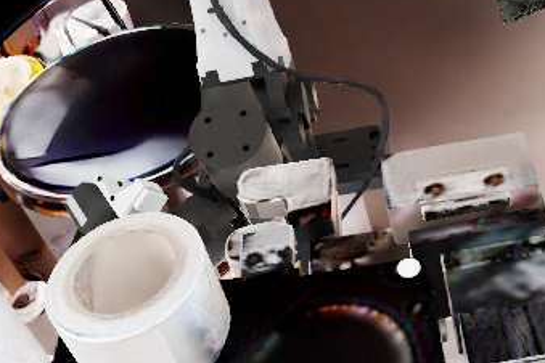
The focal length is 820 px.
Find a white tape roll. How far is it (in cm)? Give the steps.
Pixel: (171, 289)
Opposite edges: (45, 294), (225, 294)
Apparent size = 225 − 45 = 180 px
Actual size ≈ 6.6 cm
Distance from the camera = focal length × actual size ÷ apparent size = 820 × 6.6 ÷ 180 = 30.1 cm
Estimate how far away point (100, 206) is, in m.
0.569
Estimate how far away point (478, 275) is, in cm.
34.6
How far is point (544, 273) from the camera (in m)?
0.348
